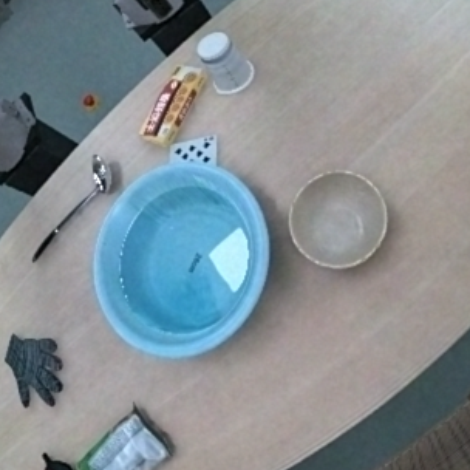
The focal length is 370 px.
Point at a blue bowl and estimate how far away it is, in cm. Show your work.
Pixel: (201, 288)
Endpoints: (181, 162), (181, 356)
Size in pixels = 356 - 162 = 194 px
Real size ≈ 25.5 cm
Depth = focal length × real size / size in pixels = 370 × 25.5 / 194 = 48.6 cm
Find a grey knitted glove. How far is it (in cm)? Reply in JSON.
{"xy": [36, 373], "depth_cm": 59.5}
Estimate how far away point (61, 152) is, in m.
0.882
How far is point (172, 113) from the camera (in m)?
0.611
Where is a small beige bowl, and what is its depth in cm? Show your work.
Pixel: (340, 223)
Endpoints: (303, 254), (372, 185)
Size in pixels = √((372 - 303)² + (254 - 185)²) = 98 px
Real size ≈ 11.8 cm
Depth = focal length × real size / size in pixels = 370 × 11.8 / 98 = 44.6 cm
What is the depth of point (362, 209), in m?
0.455
